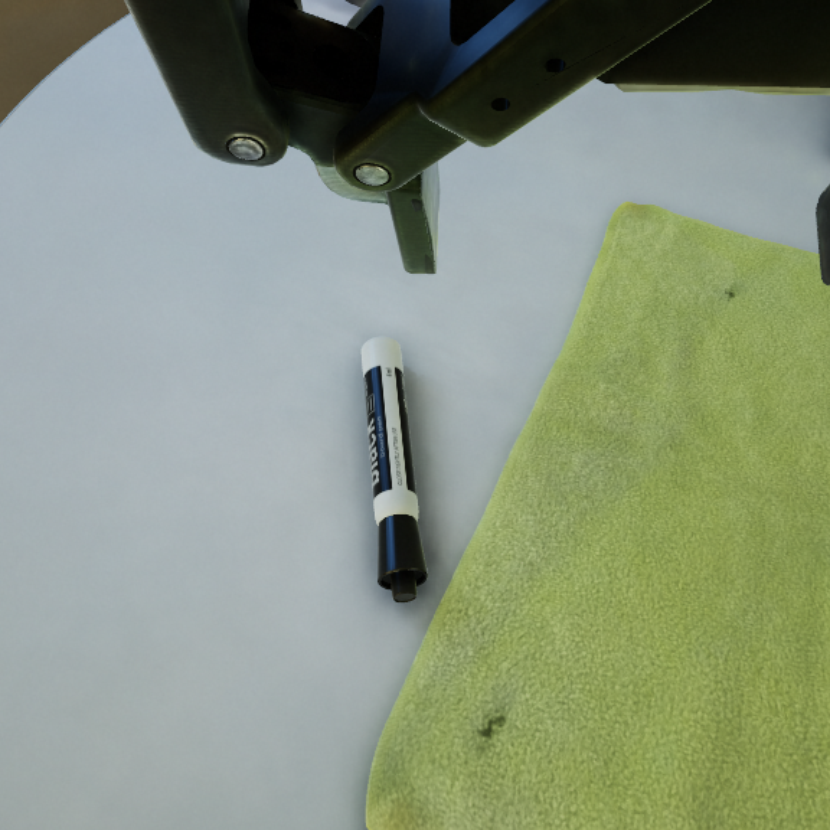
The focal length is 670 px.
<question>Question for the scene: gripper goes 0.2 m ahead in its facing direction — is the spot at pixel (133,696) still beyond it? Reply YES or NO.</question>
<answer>NO</answer>
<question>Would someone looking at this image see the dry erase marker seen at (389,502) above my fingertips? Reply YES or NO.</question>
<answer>NO</answer>
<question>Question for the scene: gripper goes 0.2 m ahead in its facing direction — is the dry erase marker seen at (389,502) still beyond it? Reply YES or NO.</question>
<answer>NO</answer>
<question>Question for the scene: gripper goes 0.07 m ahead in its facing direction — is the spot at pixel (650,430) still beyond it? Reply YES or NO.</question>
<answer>YES</answer>
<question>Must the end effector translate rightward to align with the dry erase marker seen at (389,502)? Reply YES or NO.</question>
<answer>NO</answer>
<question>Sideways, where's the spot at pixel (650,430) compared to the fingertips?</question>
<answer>right by 45 mm</answer>
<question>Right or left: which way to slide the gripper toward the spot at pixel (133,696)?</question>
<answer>left</answer>
